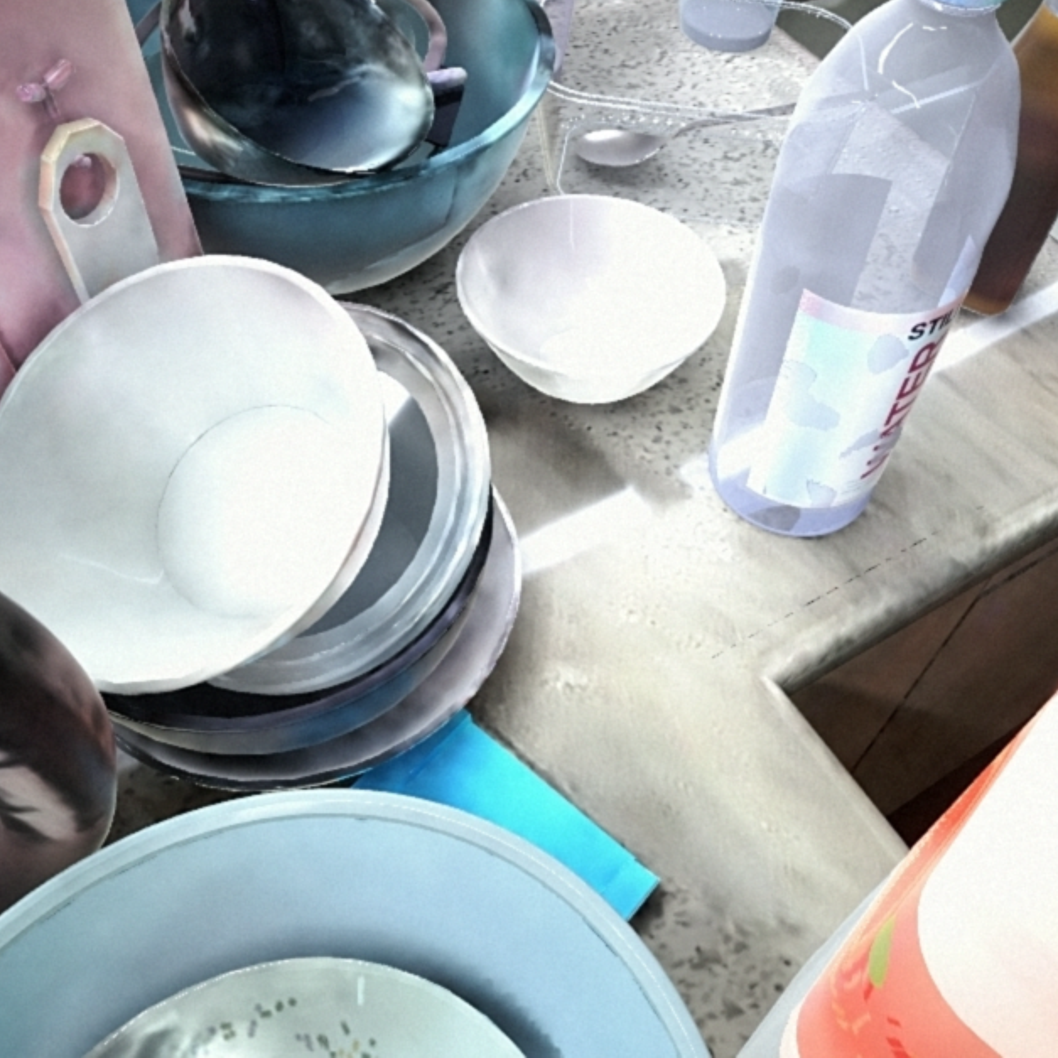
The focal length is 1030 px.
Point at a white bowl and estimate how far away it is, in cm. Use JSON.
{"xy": [235, 421], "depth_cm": 39.6}
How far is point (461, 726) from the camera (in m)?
0.404
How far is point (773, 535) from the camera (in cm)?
47.9
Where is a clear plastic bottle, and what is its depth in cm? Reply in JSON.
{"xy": [922, 86], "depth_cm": 31.4}
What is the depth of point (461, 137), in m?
0.598
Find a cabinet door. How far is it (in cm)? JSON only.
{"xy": [928, 728], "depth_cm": 87.0}
